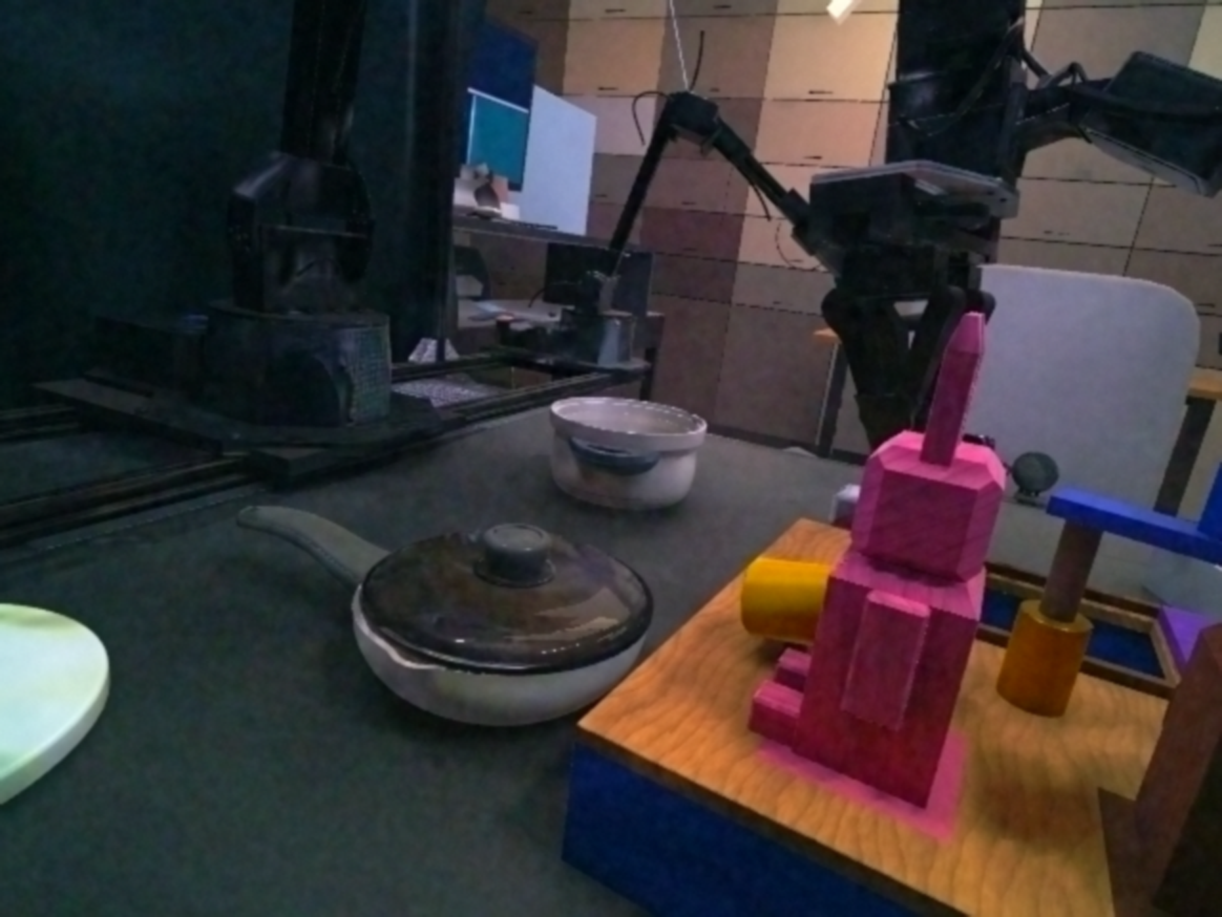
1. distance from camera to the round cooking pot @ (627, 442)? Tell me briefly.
The round cooking pot @ (627, 442) sits about 46.5 centimetres away.
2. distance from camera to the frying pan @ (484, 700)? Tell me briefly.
The frying pan @ (484, 700) sits about 23.3 centimetres away.
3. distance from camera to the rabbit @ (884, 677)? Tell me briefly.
The rabbit @ (884, 677) sits about 16.7 centimetres away.
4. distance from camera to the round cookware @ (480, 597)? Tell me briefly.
The round cookware @ (480, 597) sits about 25.8 centimetres away.
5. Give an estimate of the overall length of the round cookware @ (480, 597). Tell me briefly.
11.2 centimetres, roughly.
